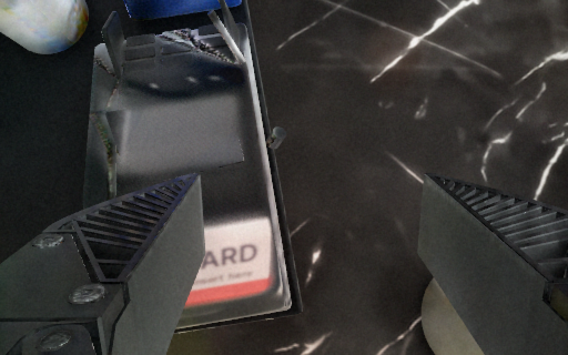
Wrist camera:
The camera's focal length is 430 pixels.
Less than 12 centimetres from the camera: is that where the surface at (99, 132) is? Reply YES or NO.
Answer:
NO
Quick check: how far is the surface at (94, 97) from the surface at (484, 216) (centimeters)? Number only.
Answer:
18.9
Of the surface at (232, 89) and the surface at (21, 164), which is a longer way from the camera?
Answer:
surface at (21, 164)
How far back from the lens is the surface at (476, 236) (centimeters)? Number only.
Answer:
9.4
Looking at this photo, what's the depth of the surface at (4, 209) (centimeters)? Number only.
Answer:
24.4
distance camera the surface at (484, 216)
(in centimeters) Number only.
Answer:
9.5
